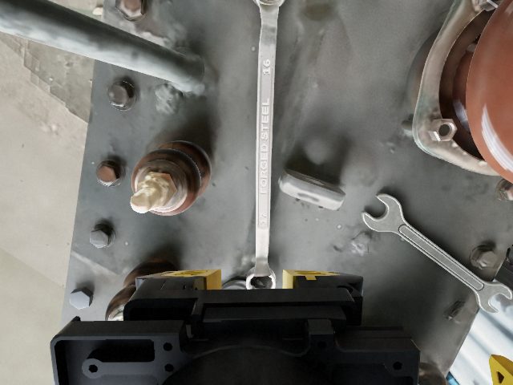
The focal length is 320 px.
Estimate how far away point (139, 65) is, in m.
0.216
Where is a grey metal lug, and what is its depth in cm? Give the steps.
Position in the image: (331, 200)
Edges: (279, 178), (342, 201)
Size in pixels = sqrt((342 - 279)^2 + (201 - 178)^2) = 67 px
True size ≈ 5.6 cm
Depth = focal length * true size / size in pixels = 320 * 5.6 / 67 = 26.7 cm
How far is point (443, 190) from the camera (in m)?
0.290
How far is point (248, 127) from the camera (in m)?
0.271
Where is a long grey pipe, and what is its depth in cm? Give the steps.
Position in the image: (88, 38)
Edges: (95, 59), (106, 24)
Size in pixels = sqrt((106 - 95)^2 + (59 - 24)^2) = 37 px
True size ≈ 2.2 cm
Depth = focal length * true size / size in pixels = 320 * 2.2 / 37 = 19.0 cm
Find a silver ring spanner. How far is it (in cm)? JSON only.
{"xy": [264, 58], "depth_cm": 23.6}
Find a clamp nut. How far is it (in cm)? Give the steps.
Position in the image: (434, 128)
Edges: (442, 118), (442, 140)
Size in pixels = 140 - 118 = 22 px
True size ≈ 1.5 cm
Depth = focal length * true size / size in pixels = 320 * 1.5 / 22 = 21.8 cm
